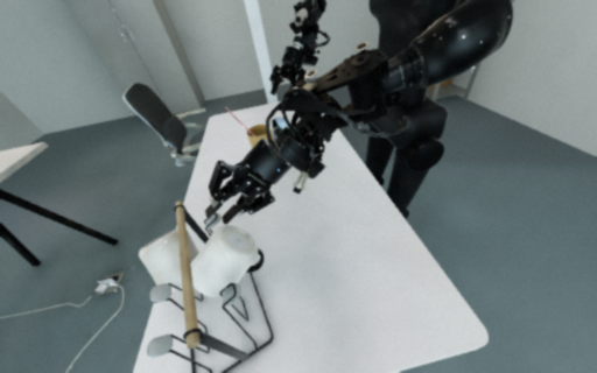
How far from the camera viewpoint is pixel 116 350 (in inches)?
41.53

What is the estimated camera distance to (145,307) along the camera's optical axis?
119.3cm

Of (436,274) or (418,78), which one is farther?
(436,274)

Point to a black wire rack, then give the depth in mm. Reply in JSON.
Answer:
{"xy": [229, 294], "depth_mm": 301}

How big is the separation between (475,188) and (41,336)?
2750 mm

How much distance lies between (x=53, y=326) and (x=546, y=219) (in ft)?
9.371

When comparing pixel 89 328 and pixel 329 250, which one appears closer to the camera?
pixel 329 250

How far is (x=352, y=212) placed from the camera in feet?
1.869

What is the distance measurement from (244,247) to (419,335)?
1.082ft

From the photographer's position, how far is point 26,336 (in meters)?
1.165

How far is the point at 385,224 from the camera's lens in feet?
1.736

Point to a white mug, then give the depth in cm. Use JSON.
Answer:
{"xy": [231, 255], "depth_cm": 33.7}

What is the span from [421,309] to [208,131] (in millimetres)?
1080

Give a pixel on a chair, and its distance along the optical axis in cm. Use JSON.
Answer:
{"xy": [161, 124], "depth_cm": 137.7}

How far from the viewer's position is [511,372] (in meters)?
0.815

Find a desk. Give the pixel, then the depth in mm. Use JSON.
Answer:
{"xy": [57, 219], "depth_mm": 1316}

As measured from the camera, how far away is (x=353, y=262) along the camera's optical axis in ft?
1.536

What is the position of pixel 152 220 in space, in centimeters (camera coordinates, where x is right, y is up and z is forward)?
(-115.5, -27.1, 169.2)

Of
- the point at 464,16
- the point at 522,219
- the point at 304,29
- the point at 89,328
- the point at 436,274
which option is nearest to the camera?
the point at 464,16

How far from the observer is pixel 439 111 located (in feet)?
2.240

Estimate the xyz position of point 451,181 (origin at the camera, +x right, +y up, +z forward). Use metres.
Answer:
(1.121, 0.038, 1.568)
